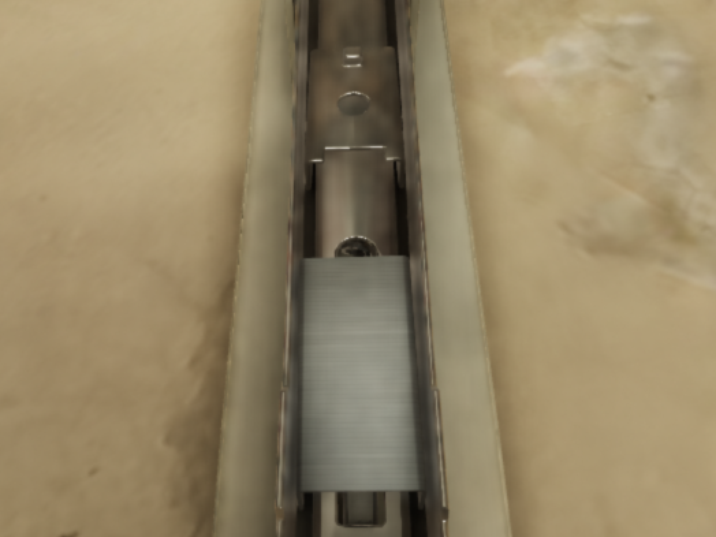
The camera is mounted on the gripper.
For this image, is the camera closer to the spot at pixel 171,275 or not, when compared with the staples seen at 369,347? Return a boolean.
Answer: False
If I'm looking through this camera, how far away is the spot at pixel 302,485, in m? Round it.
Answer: 0.08 m
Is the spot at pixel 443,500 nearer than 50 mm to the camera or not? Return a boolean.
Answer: False
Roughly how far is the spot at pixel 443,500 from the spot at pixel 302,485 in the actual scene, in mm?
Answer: 15 mm
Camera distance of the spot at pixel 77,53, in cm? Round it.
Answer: 15 cm
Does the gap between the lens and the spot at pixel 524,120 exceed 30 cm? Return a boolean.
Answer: False
